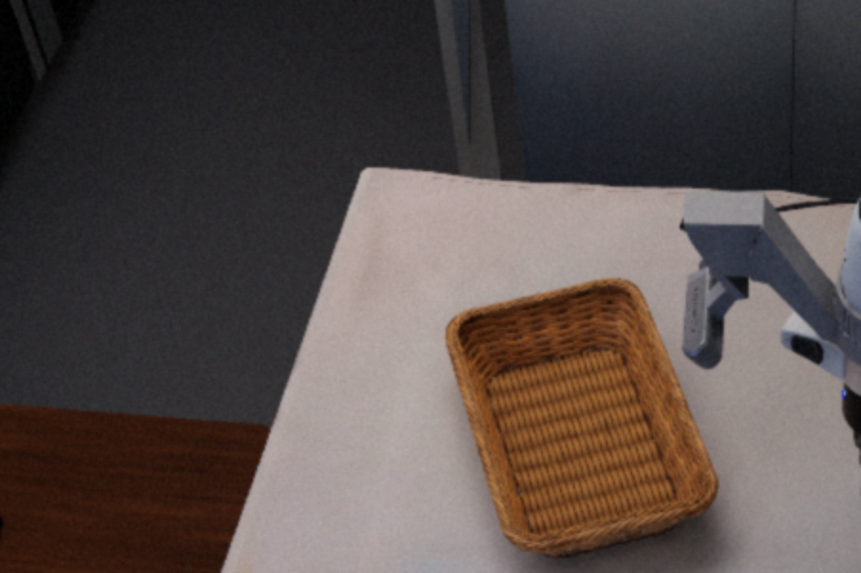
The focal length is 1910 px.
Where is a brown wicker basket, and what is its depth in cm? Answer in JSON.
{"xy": [591, 467], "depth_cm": 176.4}
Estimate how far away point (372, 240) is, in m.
1.997
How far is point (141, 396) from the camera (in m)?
2.908
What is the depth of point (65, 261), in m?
3.116
